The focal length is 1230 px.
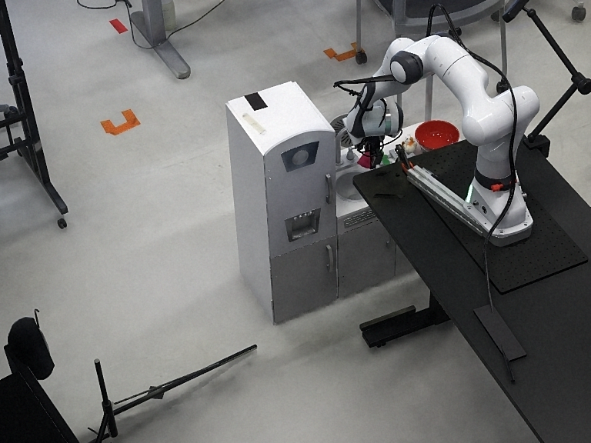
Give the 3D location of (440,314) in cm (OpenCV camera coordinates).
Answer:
(51.1, 32.7, 432.8)

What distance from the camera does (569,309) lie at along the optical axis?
3.474 m

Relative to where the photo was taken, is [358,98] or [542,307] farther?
[358,98]

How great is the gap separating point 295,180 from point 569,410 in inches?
48.22

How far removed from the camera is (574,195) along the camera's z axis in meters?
3.804

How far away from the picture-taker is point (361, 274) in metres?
4.478

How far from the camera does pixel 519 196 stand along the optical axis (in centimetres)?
360.9

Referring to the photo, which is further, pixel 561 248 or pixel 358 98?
pixel 358 98

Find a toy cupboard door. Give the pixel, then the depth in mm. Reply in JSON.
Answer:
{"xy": [369, 263], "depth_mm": 4459}

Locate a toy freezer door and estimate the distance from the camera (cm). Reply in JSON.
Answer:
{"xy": [290, 273], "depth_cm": 429.0}

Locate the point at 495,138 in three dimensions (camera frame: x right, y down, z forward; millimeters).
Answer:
(558, -233, 3429)

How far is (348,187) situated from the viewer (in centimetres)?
438.0

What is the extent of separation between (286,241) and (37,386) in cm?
98.7

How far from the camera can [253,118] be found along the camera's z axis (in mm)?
4002

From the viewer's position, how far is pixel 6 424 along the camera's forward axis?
3.586 meters

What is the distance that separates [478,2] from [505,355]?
2104 mm

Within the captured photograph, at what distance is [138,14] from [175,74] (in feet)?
1.597

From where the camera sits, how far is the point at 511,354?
3.355 metres

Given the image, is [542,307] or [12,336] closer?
[542,307]
